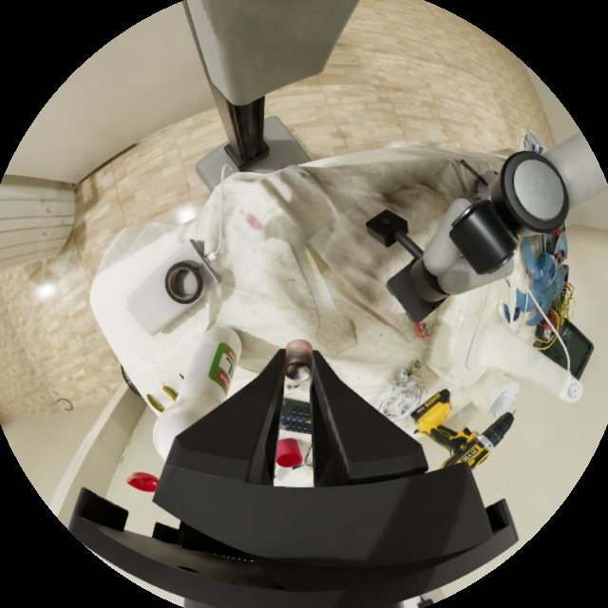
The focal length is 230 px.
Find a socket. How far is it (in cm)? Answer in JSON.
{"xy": [299, 362], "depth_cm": 10.3}
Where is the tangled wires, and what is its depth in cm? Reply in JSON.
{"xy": [553, 314], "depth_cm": 48.4}
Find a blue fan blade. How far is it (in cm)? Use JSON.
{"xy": [539, 290], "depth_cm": 42.0}
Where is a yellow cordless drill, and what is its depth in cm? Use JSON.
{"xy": [474, 443], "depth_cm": 30.6}
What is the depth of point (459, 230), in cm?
15.3
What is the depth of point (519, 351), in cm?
26.9
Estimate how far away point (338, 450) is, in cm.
4.5
